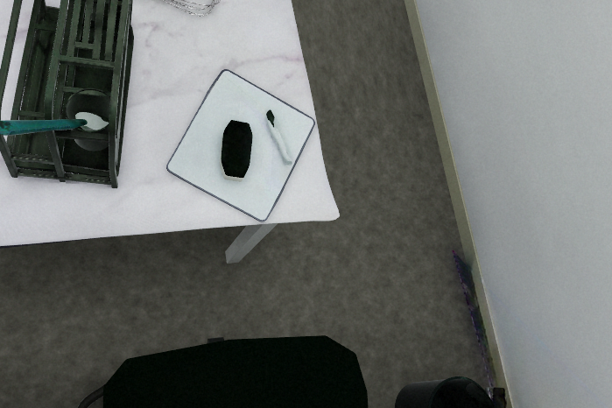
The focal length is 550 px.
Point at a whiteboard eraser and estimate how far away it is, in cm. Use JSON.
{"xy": [233, 170], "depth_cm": 102.9}
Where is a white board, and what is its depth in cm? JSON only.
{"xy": [200, 143], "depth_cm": 106.0}
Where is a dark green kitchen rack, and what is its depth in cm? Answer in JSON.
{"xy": [64, 69], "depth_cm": 84.4}
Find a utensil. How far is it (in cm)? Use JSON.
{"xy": [93, 119], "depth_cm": 90.1}
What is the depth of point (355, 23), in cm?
219.2
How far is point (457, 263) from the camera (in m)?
1.915
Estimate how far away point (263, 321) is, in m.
1.671
